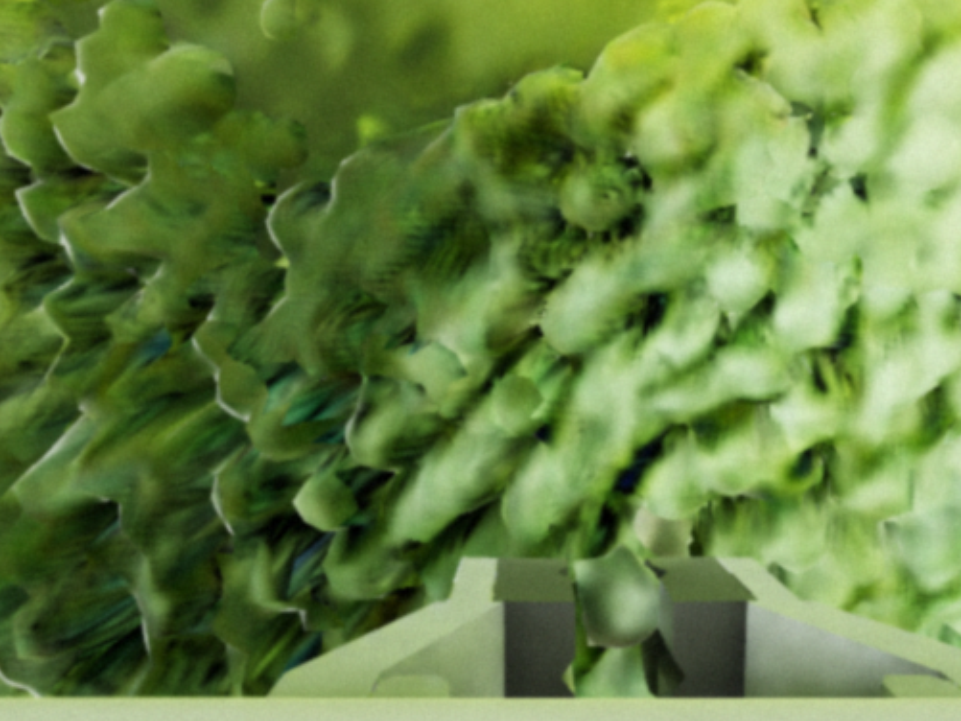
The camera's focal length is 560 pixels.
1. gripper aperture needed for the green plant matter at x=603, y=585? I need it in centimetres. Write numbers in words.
One centimetre.
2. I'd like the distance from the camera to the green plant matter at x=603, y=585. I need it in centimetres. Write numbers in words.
Seven centimetres.
